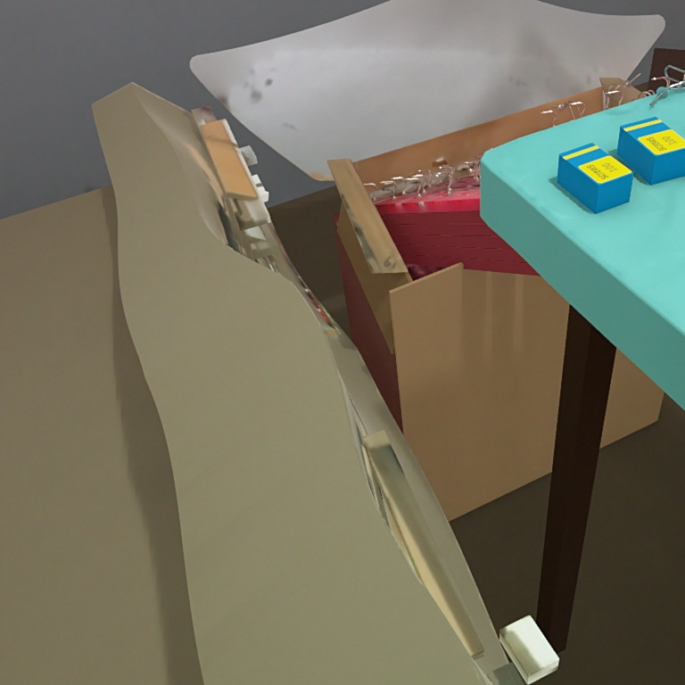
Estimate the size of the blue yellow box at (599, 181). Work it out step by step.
True size: about 7.3 cm
Edge pixels: (561, 153), (626, 202)
Size in pixels = sqrt((626 - 561)^2 + (202 - 153)^2) = 81 px
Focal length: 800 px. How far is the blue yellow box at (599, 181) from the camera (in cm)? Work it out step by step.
Distance = focal length * true size / size in pixels = 800 * 7.3 / 81 = 72.1 cm
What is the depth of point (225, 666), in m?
0.69
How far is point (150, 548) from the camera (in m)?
1.07
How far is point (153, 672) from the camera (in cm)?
94.5
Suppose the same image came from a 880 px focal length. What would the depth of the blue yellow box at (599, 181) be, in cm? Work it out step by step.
Distance = focal length * true size / size in pixels = 880 * 7.3 / 81 = 79.3 cm
